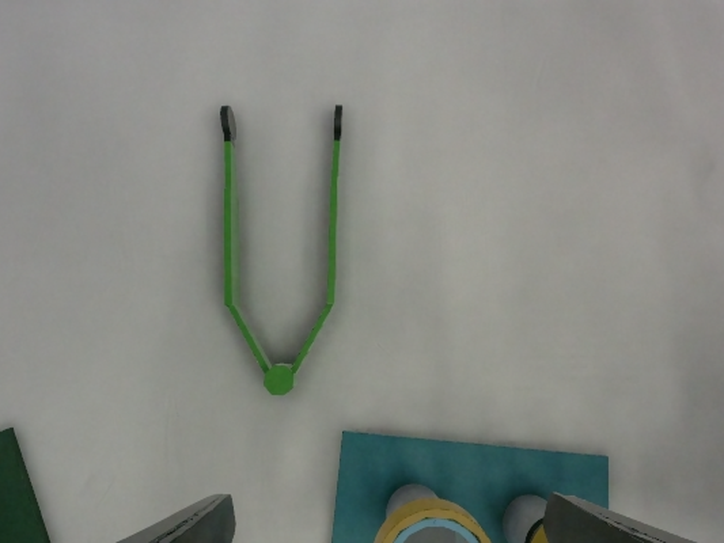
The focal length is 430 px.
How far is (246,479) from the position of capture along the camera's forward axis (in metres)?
0.23

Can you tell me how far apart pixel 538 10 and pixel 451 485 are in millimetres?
302

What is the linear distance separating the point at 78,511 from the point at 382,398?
17.1cm

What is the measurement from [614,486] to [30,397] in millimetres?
324

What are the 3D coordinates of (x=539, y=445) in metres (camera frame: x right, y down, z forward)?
(0.099, 0.097, 0.237)

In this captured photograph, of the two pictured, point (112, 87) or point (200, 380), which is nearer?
point (200, 380)

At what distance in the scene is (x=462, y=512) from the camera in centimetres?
16.5

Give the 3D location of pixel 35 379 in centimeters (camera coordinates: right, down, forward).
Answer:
(-18.0, 5.9, 23.4)

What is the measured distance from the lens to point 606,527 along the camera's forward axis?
7.5 centimetres

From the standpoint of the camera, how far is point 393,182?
0.854 feet

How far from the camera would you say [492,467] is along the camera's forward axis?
23.0cm

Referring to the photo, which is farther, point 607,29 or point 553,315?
point 607,29

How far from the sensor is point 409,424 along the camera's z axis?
237 mm

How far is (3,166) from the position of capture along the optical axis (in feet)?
0.83

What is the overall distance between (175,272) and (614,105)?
0.29m

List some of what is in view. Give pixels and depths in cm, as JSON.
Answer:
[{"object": "lorgnette", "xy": [389, 526], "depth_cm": 16.4}]

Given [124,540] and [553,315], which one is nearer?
[124,540]

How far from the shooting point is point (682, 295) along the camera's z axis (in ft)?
0.83
